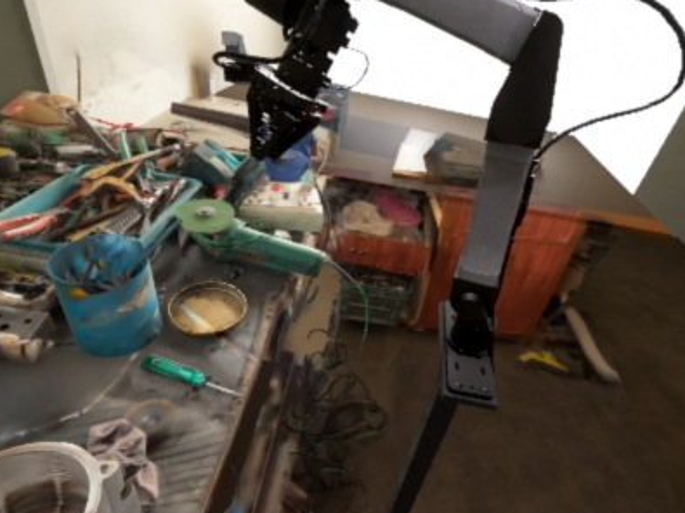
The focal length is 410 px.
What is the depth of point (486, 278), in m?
0.559
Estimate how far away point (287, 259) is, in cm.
74.5
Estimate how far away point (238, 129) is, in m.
1.012
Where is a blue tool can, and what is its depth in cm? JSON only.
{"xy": [84, 272], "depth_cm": 57.0}
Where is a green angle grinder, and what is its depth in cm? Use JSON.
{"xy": [200, 217], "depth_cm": 71.2}
